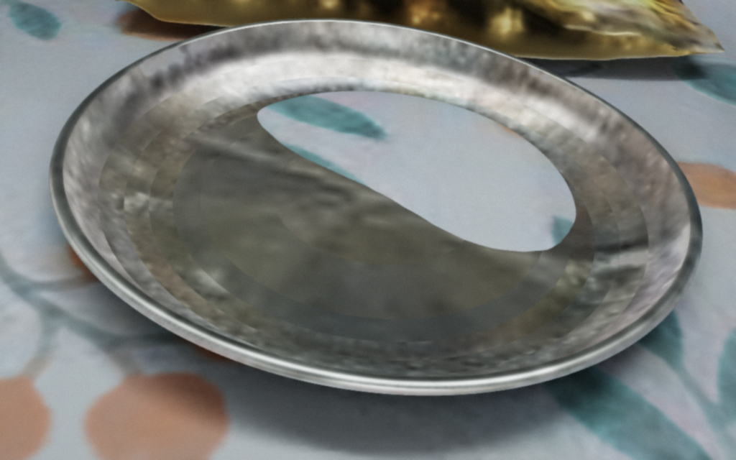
Could you estimate how far pixel (494, 198) is from the camera?
[A] 70 centimetres
[B] 18 centimetres
[C] 36 centimetres
[D] 9 centimetres
Answer:
B
Could you estimate how far the steel plate near (182, 139) is from the camera?
[A] 27 centimetres
[B] 19 centimetres
Answer:
B
Could you estimate how far pixel (633, 283) is from the camera?
[A] 16 centimetres
[B] 32 centimetres
[C] 8 centimetres
[D] 64 centimetres
Answer:
A
